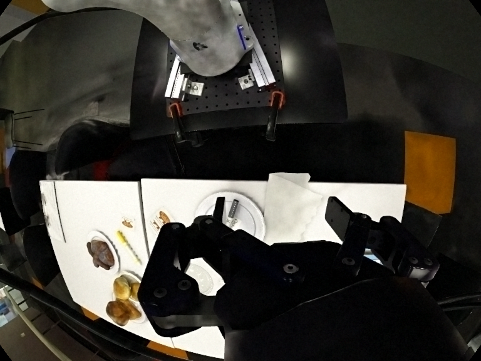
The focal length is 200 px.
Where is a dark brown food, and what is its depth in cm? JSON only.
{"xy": [102, 259], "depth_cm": 58.1}
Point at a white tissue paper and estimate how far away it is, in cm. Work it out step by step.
Position in the image: (285, 196)
Endpoints: (264, 208), (316, 210)
Span in pixels = sqrt((316 - 264)^2 + (210 - 208)^2) = 52 px
Real span ≈ 13.0 cm
Distance = focal length * real span / span in pixels = 200 * 13.0 / 52 = 50.0 cm
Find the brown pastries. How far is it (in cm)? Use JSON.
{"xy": [118, 318], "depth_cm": 55.1}
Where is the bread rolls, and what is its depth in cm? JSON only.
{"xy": [118, 287], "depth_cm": 53.8}
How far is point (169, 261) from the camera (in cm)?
7.7
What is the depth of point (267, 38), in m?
0.411
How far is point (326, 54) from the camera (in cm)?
40.3
